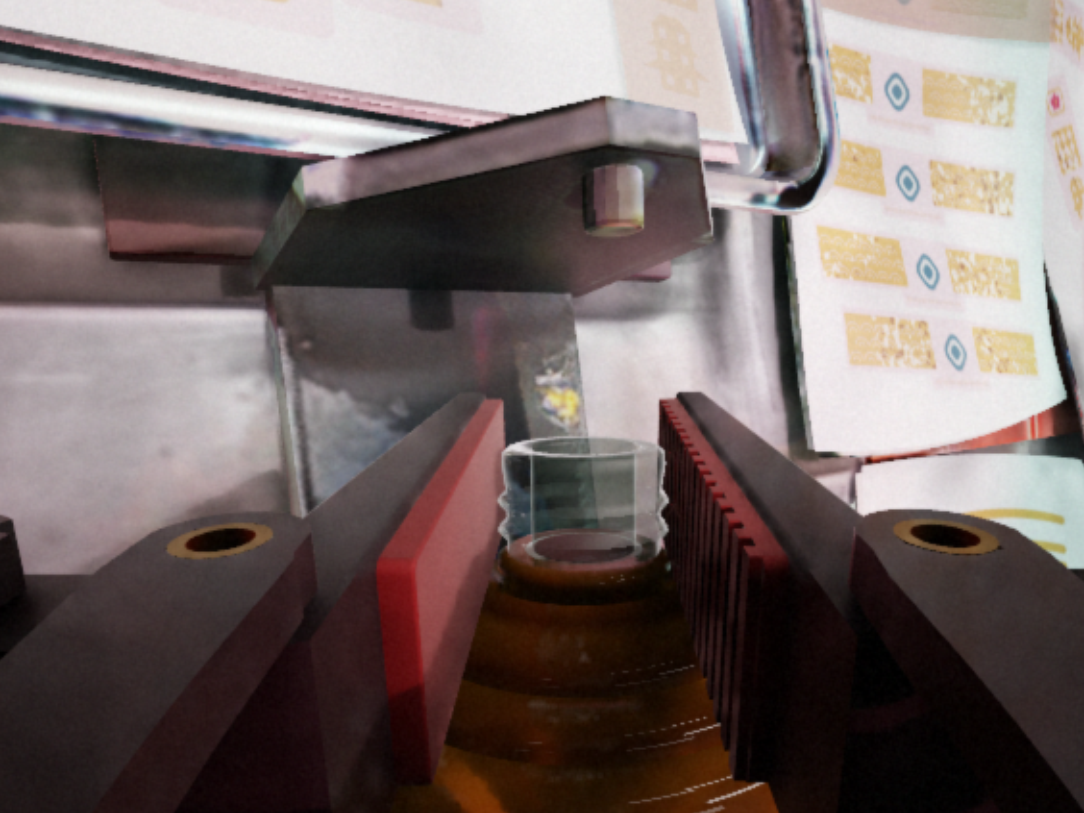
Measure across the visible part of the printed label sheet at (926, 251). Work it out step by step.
True span ≈ 22.2 cm
Edges: (914, 29), (937, 441)
Apparent span = sqrt((937 - 914)^2 + (441 - 29)^2) = 413 px
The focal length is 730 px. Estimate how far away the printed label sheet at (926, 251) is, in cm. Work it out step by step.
Distance = focal length * true span / apparent span = 730 * 22.2 / 413 = 39.2 cm
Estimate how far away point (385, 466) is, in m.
0.079
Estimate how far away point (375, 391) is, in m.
0.228
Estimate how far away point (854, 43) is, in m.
0.365
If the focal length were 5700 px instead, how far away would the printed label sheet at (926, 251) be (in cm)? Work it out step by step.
Distance = focal length * true span / apparent span = 5700 * 22.2 / 413 = 306.4 cm
